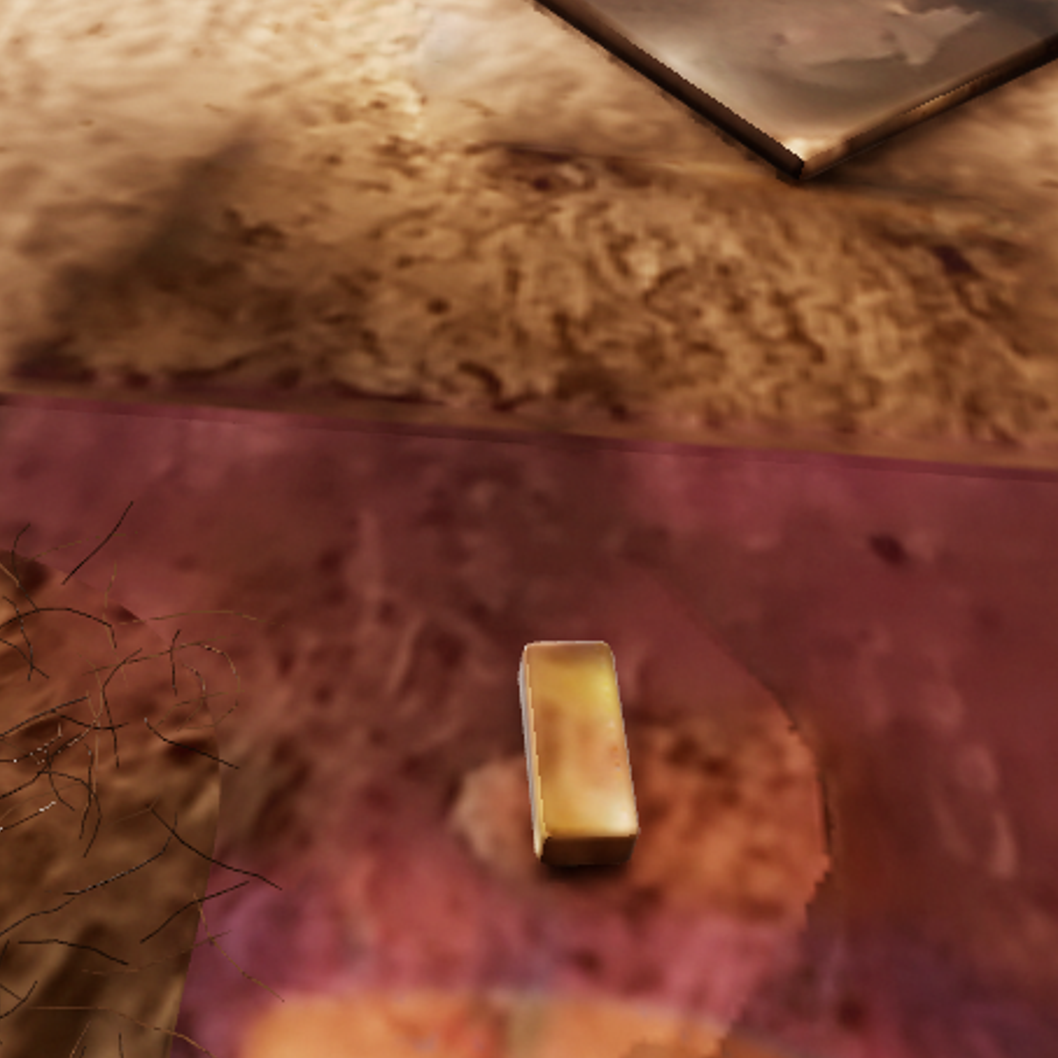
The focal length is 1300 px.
Question: The small yellow brown block — real length (cm)? Round it. Reply in plain English.
Answer: Probably 5 cm.

Question: Could a parallel gripper set to 4.9 cm close around the small yellow brown block? Answer yes or no.
Answer: Yes.

Question: Quick check: how far is the small yellow brown block at [579, 744] from the dark brown board at [842, 36] (cm)? Round it. Reply in plain English.
Answer: Roughly 33 cm.

Question: what is distance of the dark brown board to the camera
(in cm) Round it. Reply in plain English.
Answer: About 47 cm.

